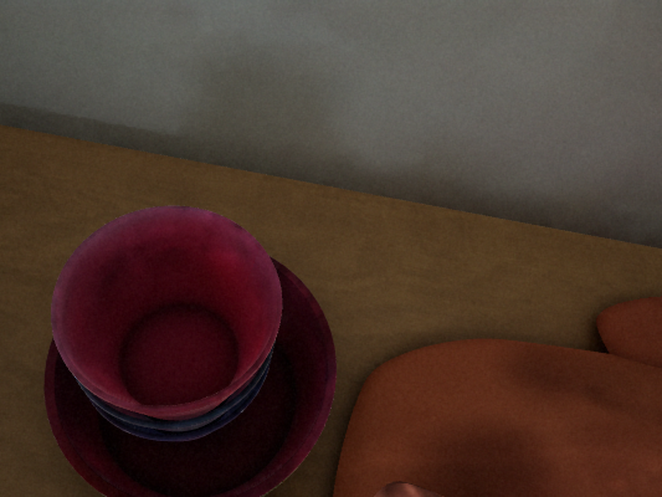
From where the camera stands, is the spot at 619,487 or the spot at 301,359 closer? spot at 619,487
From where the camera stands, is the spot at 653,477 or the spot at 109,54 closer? spot at 653,477
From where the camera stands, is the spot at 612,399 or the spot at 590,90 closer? spot at 612,399
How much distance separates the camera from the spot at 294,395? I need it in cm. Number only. 28.4
